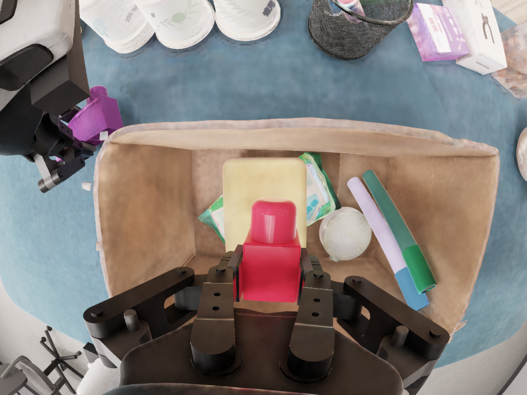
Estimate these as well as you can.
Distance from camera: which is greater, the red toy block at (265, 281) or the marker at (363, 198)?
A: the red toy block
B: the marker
B
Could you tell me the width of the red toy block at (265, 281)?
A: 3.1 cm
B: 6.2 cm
A
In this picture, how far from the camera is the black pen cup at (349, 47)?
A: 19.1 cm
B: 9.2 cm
A
